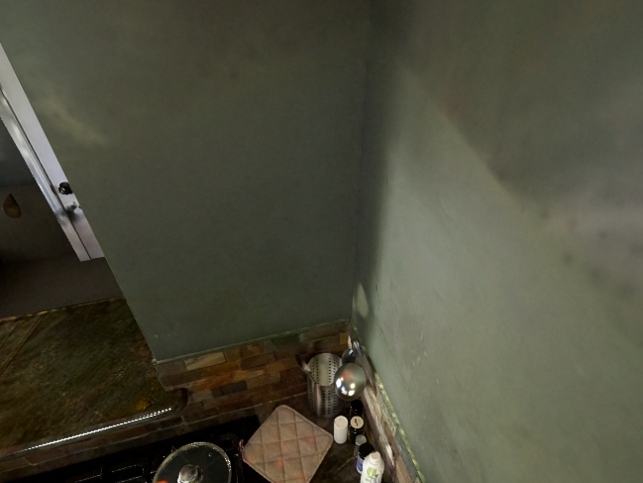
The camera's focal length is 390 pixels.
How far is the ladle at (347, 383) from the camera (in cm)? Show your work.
Real size ≈ 8.8 cm
Opposite edges: (337, 394), (362, 368)
Size in pixels = √((362 - 337)² + (394 - 368)²) = 36 px
Depth = focal length × real size / size in pixels = 390 × 8.8 / 36 = 95.3 cm
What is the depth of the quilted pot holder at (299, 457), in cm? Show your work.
Real size ≈ 19.7 cm
Opposite edges: (264, 476), (304, 416)
Size in pixels = √((304 - 264)² + (476 - 416)²) = 72 px
Depth = focal length × real size / size in pixels = 390 × 19.7 / 72 = 106.7 cm
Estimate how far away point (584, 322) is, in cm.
33.5
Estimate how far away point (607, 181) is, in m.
0.290
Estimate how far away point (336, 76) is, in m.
0.667
